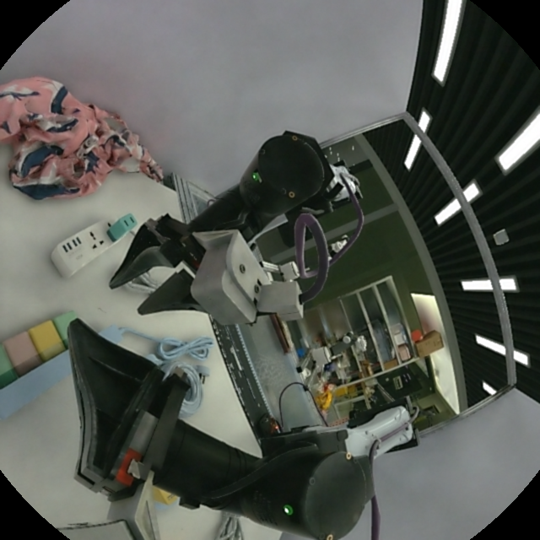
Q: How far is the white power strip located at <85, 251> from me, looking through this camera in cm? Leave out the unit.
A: 28.5
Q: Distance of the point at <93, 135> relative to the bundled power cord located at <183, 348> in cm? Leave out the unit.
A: 46.8
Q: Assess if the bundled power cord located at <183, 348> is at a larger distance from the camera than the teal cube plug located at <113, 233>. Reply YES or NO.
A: YES
